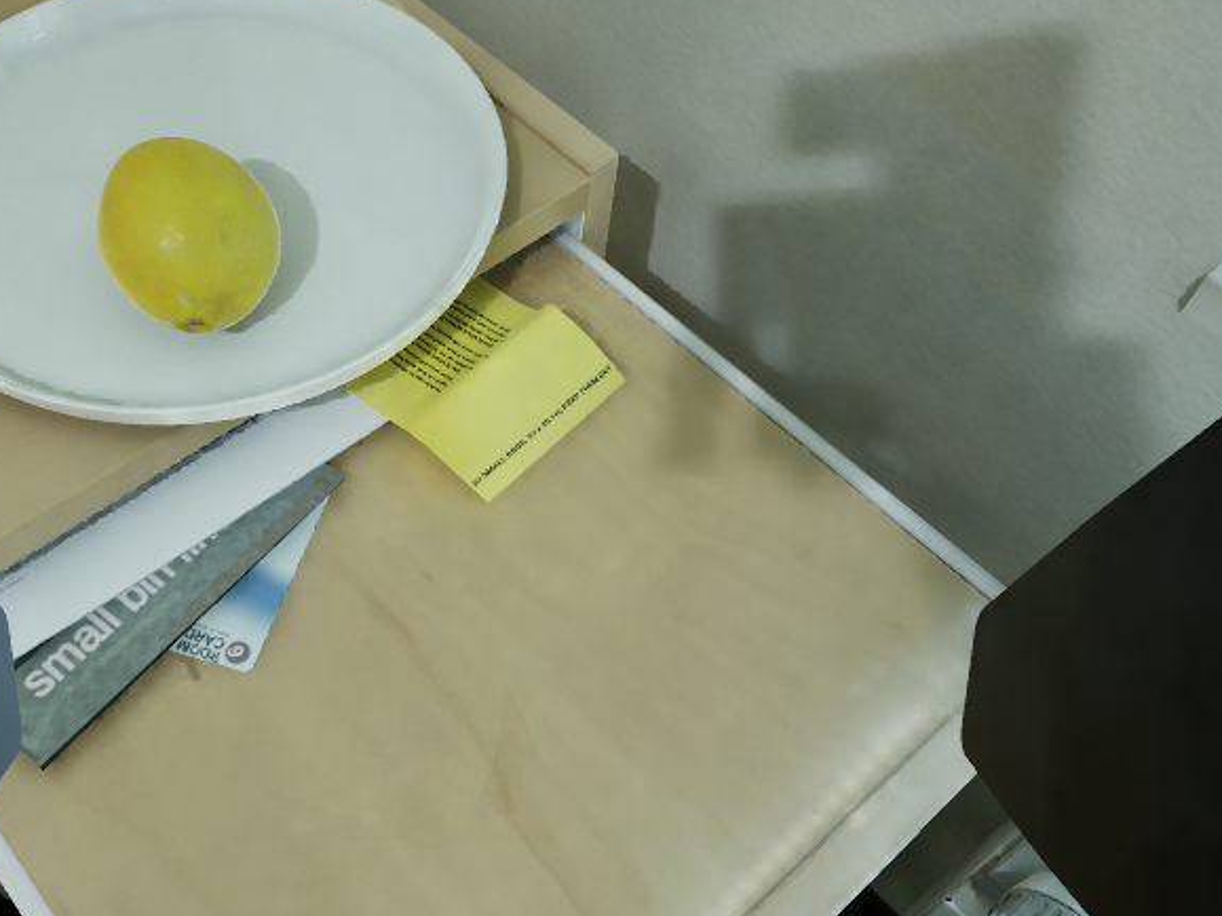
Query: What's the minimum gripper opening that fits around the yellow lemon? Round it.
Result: About 3 inches, judging by the image.
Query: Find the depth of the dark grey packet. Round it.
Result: 18 inches.
